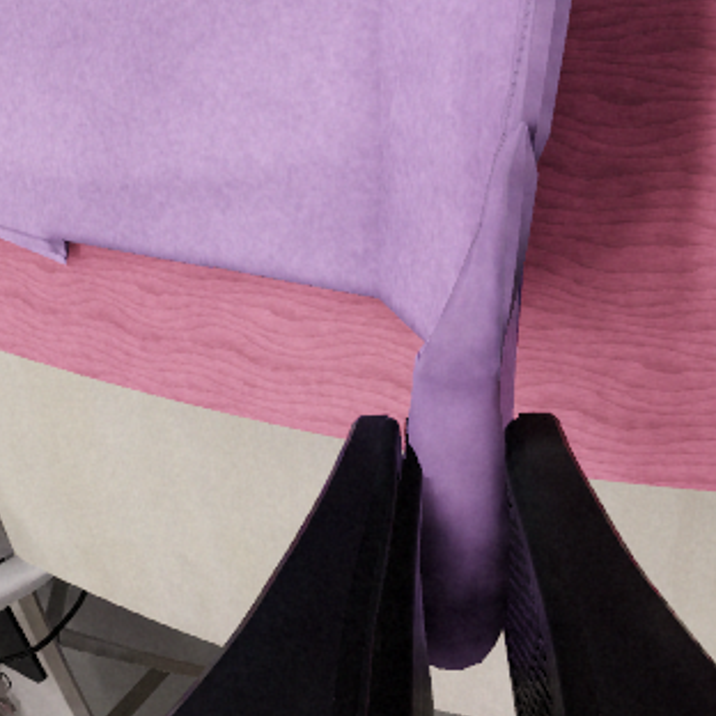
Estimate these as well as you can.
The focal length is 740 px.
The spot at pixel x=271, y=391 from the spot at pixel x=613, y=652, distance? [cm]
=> 23.1
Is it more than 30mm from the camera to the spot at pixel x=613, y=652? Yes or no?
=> Yes
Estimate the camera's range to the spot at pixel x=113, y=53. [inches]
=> 9.5
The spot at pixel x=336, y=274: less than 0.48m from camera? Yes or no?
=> Yes
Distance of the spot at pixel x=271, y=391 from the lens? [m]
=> 0.280
